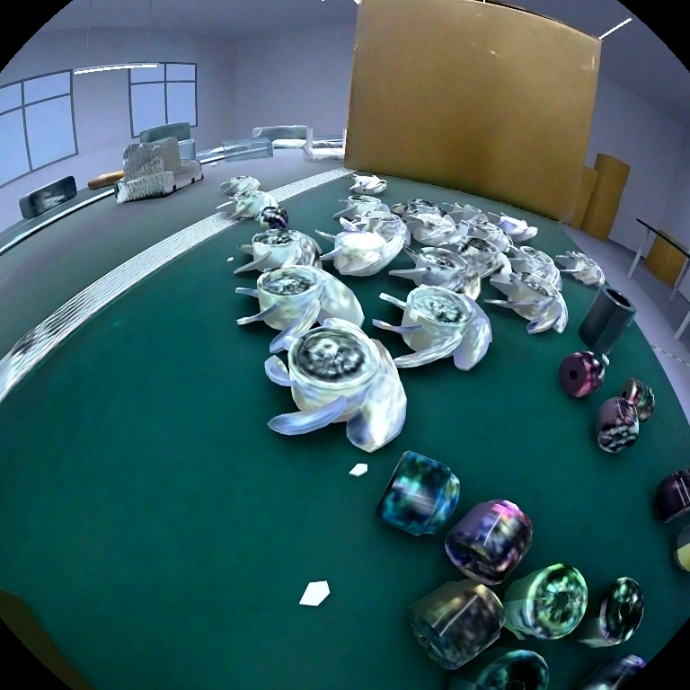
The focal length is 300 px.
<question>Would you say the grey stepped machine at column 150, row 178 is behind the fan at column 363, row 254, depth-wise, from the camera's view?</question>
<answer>Yep</answer>
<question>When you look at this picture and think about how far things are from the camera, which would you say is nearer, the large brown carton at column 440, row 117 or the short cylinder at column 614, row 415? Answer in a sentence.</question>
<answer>Of the large brown carton at column 440, row 117 and the short cylinder at column 614, row 415, nearest the camera position is the short cylinder.</answer>
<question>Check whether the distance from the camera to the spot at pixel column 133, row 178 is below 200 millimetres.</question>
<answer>Nope</answer>
